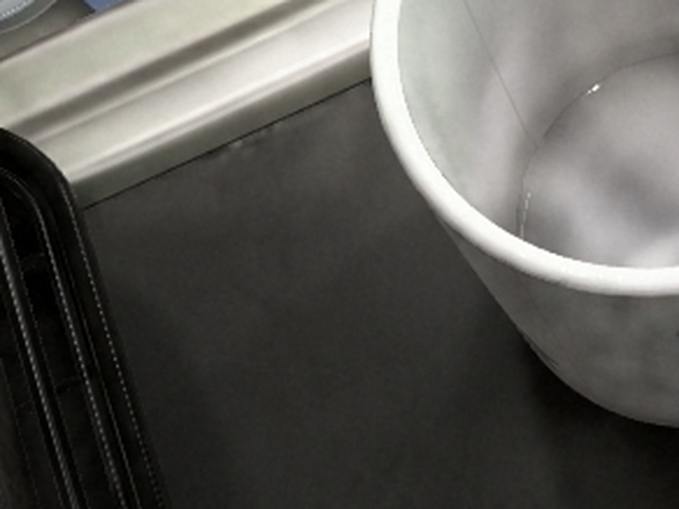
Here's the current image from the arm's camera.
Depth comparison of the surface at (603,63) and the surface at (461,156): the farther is the surface at (603,63).
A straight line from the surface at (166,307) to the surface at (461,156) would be 10.0 cm long.
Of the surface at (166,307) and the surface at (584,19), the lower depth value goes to the surface at (584,19).
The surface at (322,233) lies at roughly 33.6 cm from the camera.
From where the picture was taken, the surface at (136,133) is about 35.2 cm away.
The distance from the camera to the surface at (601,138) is 31.4 cm.
